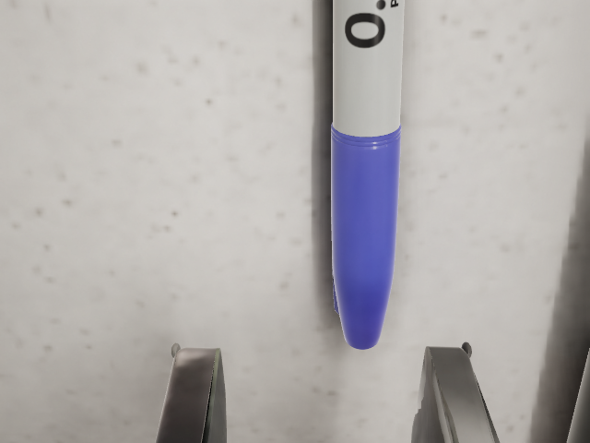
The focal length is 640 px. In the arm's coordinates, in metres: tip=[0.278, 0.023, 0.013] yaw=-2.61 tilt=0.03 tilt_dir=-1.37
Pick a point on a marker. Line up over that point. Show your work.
Marker: pixel (367, 40)
Where the gripper would land: (312, 263)
Offset right in the picture ~ 0.008 m
Offset up in the picture ~ 0.052 m
Picture right, in the arm's axes = (cos(yaw), sin(yaw)) = (cos(-2.61), sin(-2.61)) = (-0.862, -0.507)
Picture up, in the arm's axes = (-sin(yaw), cos(yaw)) = (0.507, -0.862)
Move = offset right * picture right + offset up * picture up = 0.008 * (-0.862, -0.507) + 0.052 * (0.507, -0.862) = (0.019, -0.049) m
Goal = tip + move = (0.278, 0.023) + (0.019, -0.049) = (0.297, -0.026) m
Length of the move = sqrt(0.019**2 + (-0.049)**2) = 0.053 m
Lined up before moving (within 0.02 m)? 0.053 >= 0.02, so no
